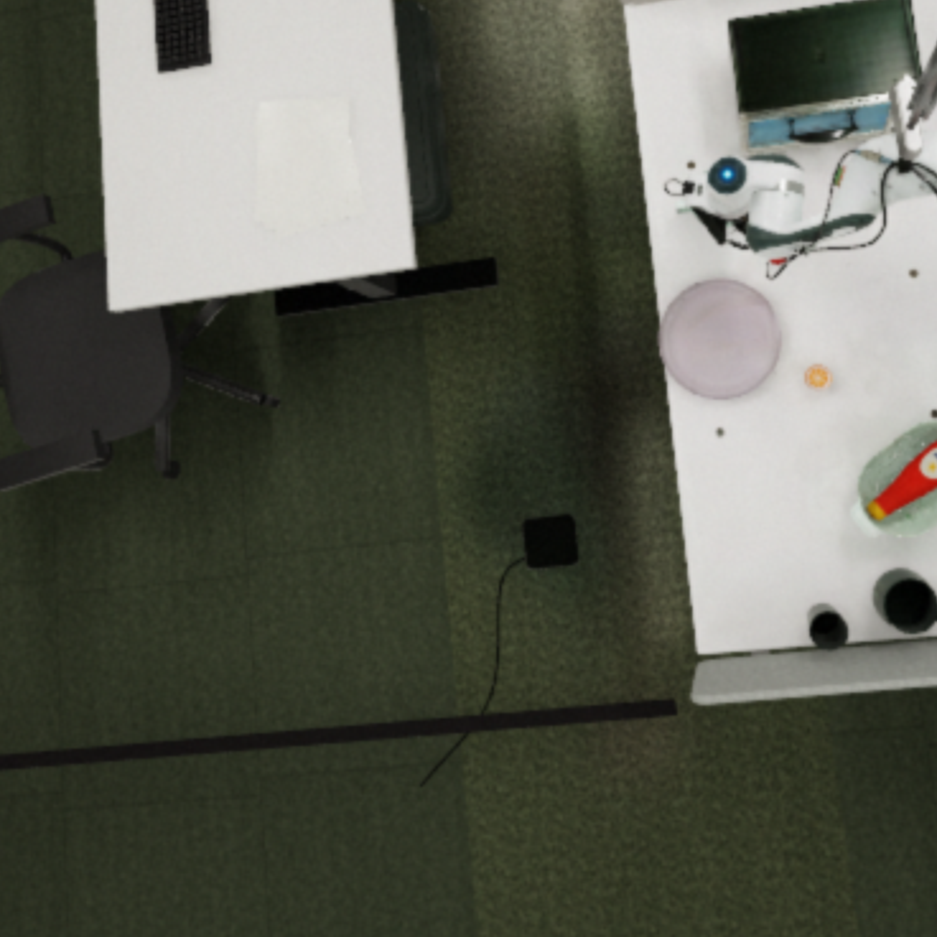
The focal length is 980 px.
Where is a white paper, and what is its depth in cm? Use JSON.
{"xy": [294, 189], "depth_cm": 218.6}
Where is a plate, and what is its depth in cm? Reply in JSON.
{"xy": [726, 322], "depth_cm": 215.8}
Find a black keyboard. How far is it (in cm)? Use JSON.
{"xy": [184, 29], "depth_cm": 226.0}
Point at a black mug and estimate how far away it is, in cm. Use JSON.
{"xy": [912, 607], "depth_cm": 202.9}
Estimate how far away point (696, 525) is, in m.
2.117
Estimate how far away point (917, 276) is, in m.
2.115
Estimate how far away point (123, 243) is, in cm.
223.5
